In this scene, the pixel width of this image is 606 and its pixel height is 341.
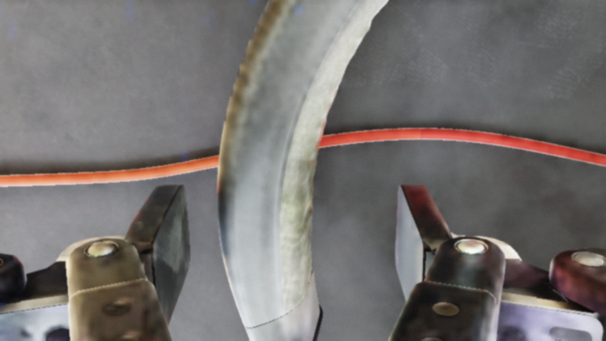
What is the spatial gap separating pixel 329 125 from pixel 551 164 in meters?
0.070

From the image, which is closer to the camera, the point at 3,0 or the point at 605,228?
the point at 3,0

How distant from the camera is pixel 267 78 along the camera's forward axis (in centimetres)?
13.7

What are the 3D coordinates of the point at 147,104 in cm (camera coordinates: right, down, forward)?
(-4.7, -2.0, 19.5)

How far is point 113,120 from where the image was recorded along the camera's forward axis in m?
0.197

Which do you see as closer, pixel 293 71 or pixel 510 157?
pixel 293 71

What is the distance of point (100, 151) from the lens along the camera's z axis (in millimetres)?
200

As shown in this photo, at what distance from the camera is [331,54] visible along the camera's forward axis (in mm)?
139

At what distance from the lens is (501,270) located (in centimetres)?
10.8

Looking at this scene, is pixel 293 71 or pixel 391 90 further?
pixel 391 90

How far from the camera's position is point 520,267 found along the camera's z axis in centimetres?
11.9

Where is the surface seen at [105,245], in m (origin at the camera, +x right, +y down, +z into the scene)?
(-0.035, 0.013, 0.115)

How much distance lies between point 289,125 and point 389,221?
0.251 ft

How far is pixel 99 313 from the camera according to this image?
8.6 cm

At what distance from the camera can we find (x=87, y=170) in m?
0.202

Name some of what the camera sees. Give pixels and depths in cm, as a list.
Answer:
- headphones [268, 117]: 14.0 cm
- red mouse cable [578, 154]: 19.7 cm

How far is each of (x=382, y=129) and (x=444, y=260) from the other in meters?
0.090

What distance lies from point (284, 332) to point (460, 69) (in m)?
0.092
